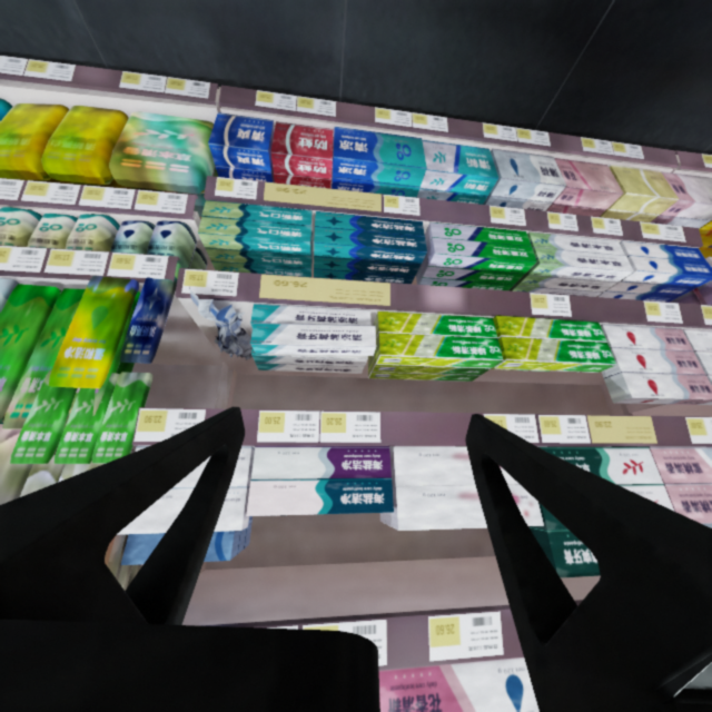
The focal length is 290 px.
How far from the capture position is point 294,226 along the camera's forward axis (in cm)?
58.8

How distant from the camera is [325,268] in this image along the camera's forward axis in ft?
2.125

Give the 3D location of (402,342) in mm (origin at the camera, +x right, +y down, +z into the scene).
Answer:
(81, -24, 511)

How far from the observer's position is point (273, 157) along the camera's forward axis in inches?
24.98

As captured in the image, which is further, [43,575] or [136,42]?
[136,42]

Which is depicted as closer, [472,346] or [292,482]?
[292,482]

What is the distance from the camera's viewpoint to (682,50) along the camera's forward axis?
0.716 meters

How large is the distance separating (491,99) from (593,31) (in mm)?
227

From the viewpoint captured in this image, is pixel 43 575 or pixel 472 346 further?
pixel 472 346

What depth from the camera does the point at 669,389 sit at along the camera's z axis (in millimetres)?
543

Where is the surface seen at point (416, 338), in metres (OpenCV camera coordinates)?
(0.108, -0.031, 0.517)

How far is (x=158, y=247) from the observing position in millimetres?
525

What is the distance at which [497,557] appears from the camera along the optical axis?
92 mm

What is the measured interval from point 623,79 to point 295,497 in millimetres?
1264

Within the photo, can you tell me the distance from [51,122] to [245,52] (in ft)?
1.493

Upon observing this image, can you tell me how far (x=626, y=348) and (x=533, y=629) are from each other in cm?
69.8

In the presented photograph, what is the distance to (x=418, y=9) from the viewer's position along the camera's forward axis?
64.8 centimetres
